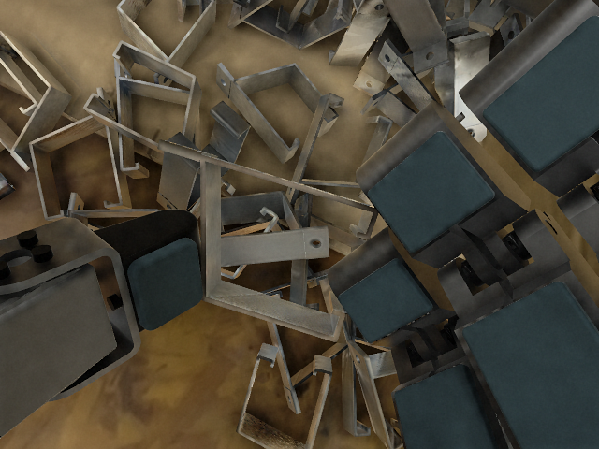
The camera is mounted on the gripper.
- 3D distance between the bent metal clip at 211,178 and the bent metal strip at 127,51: 13.0cm
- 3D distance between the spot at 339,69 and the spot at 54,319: 23.4cm
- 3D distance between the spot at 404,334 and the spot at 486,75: 7.1cm
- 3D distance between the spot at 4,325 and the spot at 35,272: 1.1cm
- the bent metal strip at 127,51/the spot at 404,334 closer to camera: the spot at 404,334
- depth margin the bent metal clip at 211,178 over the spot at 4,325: 4.3cm
